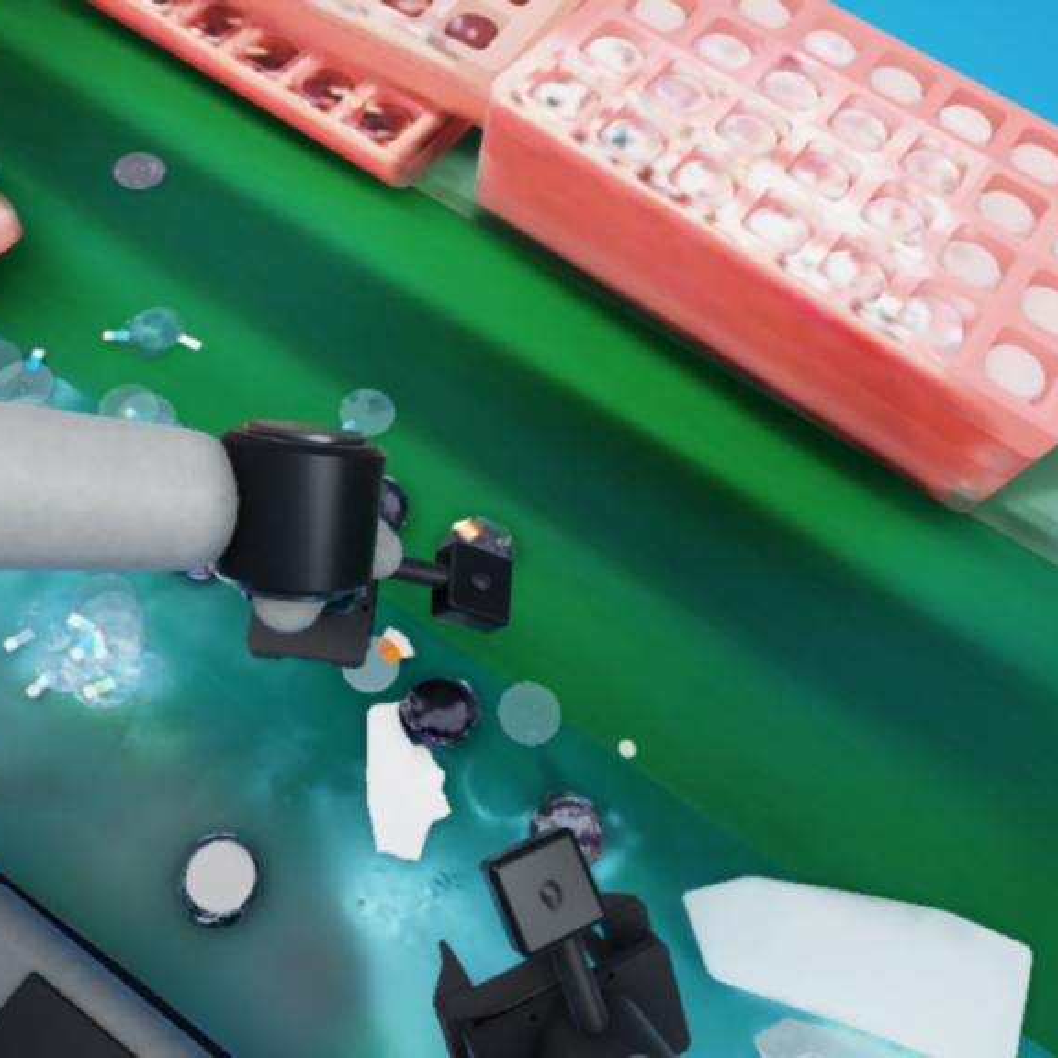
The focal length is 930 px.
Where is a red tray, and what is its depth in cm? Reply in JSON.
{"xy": [943, 495], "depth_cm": 74.7}
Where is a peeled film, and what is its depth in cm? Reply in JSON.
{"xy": [157, 331], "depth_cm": 74.7}
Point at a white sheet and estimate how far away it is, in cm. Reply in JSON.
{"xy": [959, 989], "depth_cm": 59.1}
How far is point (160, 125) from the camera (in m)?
0.849
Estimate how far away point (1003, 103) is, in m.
0.800
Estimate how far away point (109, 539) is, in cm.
32.0
